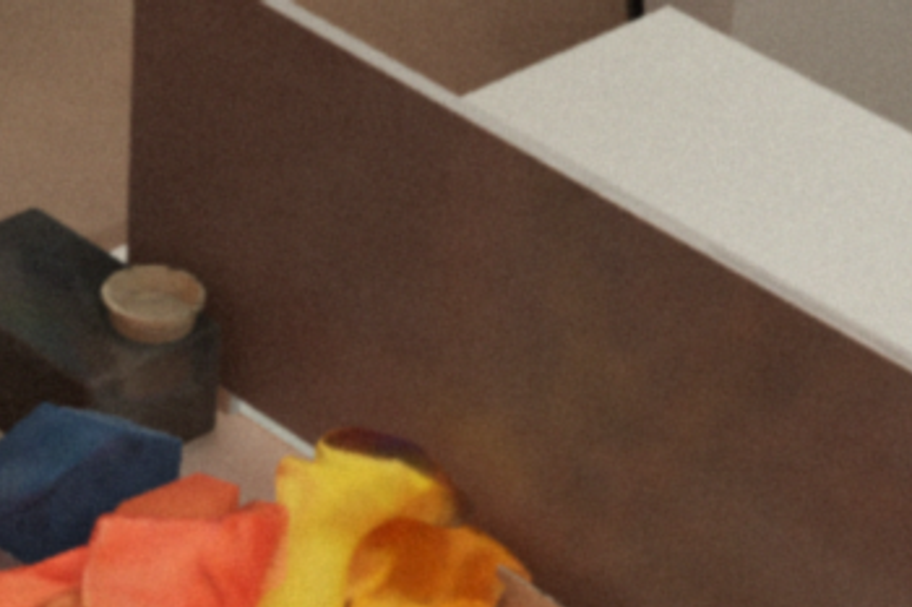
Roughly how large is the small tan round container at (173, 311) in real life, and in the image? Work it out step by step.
Real span ≈ 7.0 cm
Edges: (104, 304), (202, 304)
Span in the image = 202 − 104 = 98 px
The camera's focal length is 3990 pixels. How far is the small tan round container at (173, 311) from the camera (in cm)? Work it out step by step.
Distance = focal length × real span / span in the image = 3990 × 7.0 / 98 = 285.0 cm
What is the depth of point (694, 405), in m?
2.484
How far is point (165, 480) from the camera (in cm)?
271.9
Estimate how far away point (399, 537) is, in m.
2.634
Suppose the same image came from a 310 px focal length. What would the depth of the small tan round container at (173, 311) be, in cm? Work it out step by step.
Distance = focal length × real span / span in the image = 310 × 7.0 / 98 = 22.1 cm
